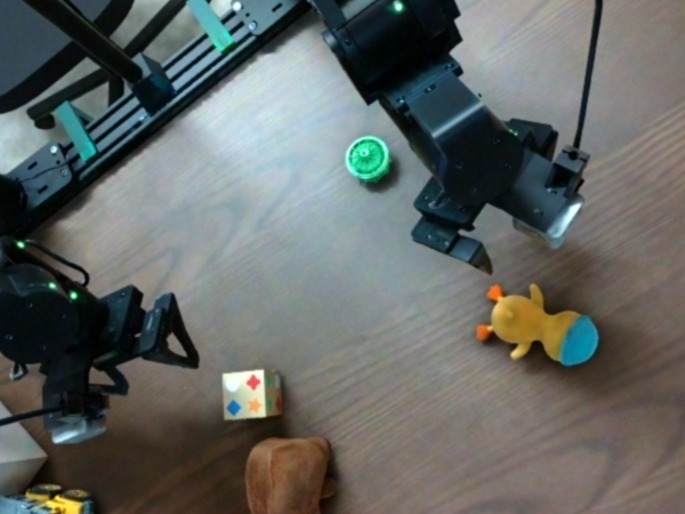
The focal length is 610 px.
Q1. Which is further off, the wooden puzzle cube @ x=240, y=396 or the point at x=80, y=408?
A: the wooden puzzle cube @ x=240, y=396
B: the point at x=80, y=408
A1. A

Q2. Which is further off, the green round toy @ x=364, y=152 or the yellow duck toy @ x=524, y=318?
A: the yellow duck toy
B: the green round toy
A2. B

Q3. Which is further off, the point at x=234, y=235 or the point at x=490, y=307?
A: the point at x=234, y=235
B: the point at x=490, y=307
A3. A

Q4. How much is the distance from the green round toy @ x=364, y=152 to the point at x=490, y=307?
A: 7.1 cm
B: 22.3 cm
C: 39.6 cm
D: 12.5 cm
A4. B

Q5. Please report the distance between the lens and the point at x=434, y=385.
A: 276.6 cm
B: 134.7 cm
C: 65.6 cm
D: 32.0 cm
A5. C

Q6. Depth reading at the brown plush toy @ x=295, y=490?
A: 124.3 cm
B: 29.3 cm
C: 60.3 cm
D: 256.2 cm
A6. C

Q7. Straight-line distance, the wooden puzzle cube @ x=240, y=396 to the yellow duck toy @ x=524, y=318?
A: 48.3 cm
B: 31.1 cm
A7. B

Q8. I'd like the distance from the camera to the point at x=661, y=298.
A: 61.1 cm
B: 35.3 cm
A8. A

